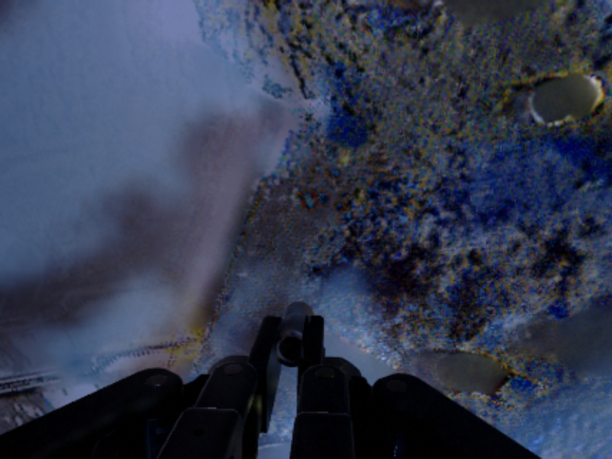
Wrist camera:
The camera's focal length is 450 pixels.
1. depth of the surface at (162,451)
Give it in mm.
85 millimeters.
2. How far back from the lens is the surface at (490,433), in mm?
93 millimeters.
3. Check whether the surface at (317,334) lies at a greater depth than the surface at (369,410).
Yes.
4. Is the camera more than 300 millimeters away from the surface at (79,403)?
No.
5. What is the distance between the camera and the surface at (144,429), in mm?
111 millimeters.
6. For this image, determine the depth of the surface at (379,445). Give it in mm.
108 millimeters.
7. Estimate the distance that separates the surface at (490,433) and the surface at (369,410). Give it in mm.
29 millimeters.
